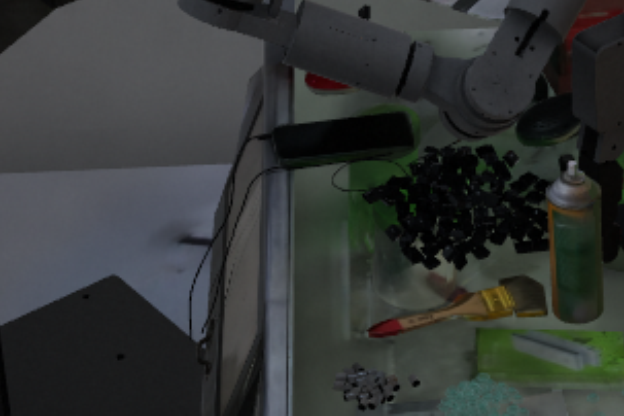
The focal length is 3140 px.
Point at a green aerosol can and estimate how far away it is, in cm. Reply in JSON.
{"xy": [585, 219], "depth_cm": 346.8}
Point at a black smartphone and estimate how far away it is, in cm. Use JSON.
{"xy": [379, 130], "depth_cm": 386.1}
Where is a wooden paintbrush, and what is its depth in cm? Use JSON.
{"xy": [511, 297], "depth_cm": 357.9}
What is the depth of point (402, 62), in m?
3.35
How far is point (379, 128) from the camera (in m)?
3.86
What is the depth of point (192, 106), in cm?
522.0
